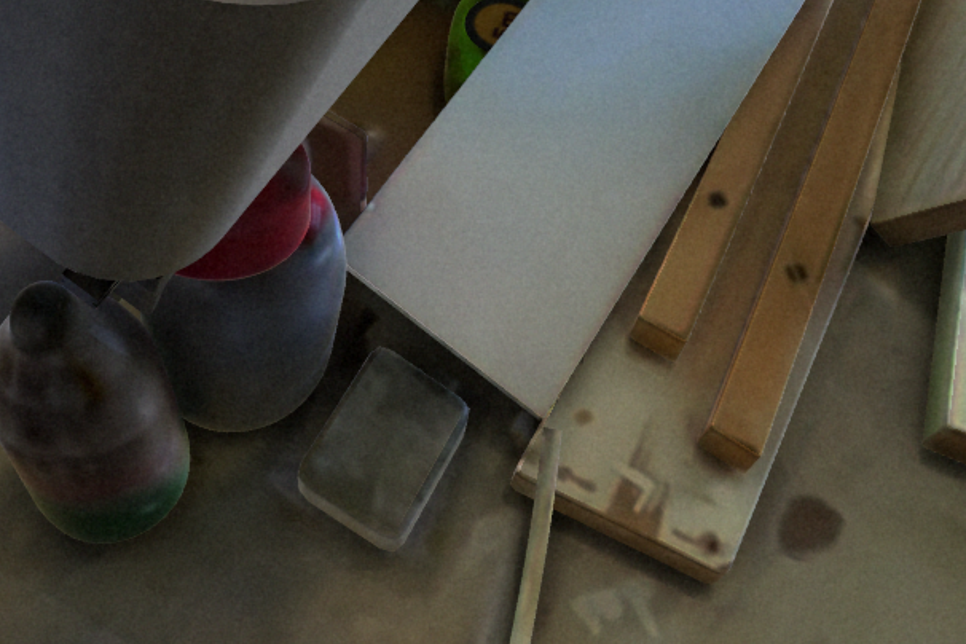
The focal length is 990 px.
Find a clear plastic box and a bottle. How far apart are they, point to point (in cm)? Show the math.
Clear plastic box: at (394, 423), depth ≈ 34.8 cm
Bottle: at (117, 463), depth ≈ 29.7 cm
Gap across the image ≈ 8.4 cm
Depth gap = 34.8 − 29.7 = 5.1 cm
Straight-line distance = √(gap across the image² + depth gap²) = √(8.4² + 5.1²) = 9.8 cm
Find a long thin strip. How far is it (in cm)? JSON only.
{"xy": [528, 593], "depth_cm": 32.7}
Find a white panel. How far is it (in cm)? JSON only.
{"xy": [584, 166], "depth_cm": 38.3}
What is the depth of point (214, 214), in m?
0.14
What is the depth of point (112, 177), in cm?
11.6
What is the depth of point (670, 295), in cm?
36.3
